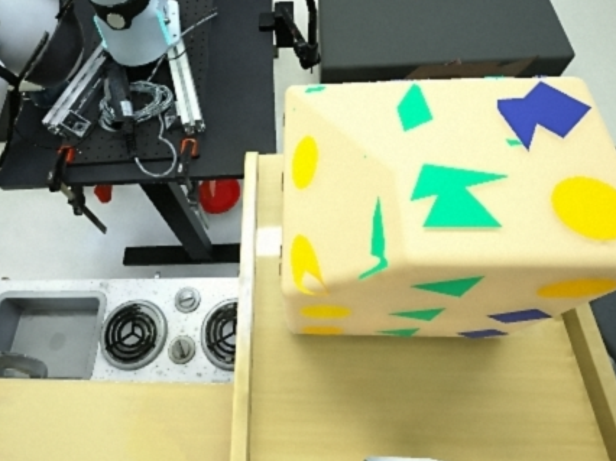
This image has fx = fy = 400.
[request] How far does the grey cable at column 146, row 111 lie from the point of view of this shot, in inches?
[reply] 31.5
[request] How far does the colorful block at column 477, row 174 lie from the point of view of this shot, in inches?
[reply] 8.5
[request] How far does point column 250, row 409 lie from the point of view of this shot, in inches?
[reply] 13.3
